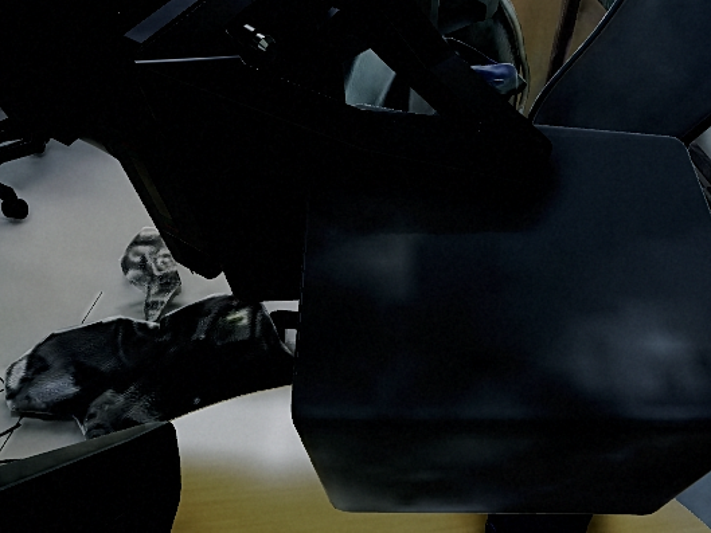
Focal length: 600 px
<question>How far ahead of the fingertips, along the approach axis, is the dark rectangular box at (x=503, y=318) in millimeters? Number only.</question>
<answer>15</answer>
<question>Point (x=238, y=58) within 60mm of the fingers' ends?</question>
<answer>no</answer>
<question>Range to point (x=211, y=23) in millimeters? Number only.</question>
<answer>119</answer>
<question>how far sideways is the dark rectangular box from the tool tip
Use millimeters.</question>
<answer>8 right</answer>
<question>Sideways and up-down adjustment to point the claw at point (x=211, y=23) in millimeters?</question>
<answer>48 left, 70 up</answer>
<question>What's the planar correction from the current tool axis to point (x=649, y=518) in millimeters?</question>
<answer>177 right, 247 down</answer>
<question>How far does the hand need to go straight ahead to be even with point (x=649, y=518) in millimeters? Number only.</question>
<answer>283</answer>
